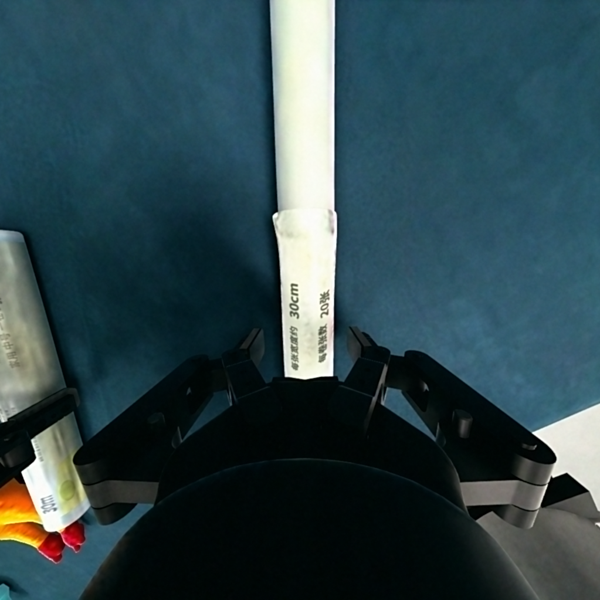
lens-to-long white tube near (305,321) distance (inches): 5.2
est. distance the point at (412,16) to the long white tube near (305,321) (inches): 8.4
more distant of the point at (338,55) / the point at (23,290): point at (23,290)
the point at (335,168) / the point at (23,290) distance (inches): 10.9
spatial distance the point at (248,185) to the point at (338,55) (inches): 4.1
